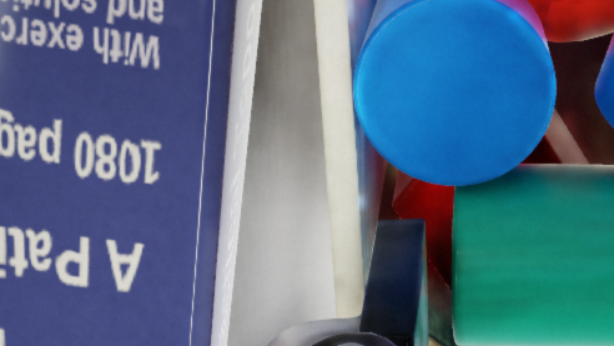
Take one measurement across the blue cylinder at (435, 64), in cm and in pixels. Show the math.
Real size ≈ 3.0 cm
Edge pixels: (369, 23), (544, 133)
Size in the image = √((544 - 369)² + (133 - 23)²) = 207 px
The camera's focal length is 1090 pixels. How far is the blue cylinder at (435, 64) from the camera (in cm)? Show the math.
Distance from the camera = focal length · real size / size in the image = 1090 · 3.0 / 207 = 15.8 cm
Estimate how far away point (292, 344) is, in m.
0.13
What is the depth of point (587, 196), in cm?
16.4
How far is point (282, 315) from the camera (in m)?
0.24
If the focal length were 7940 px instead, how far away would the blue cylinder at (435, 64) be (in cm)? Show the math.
Distance from the camera = focal length · real size / size in the image = 7940 · 3.0 / 207 = 115.1 cm
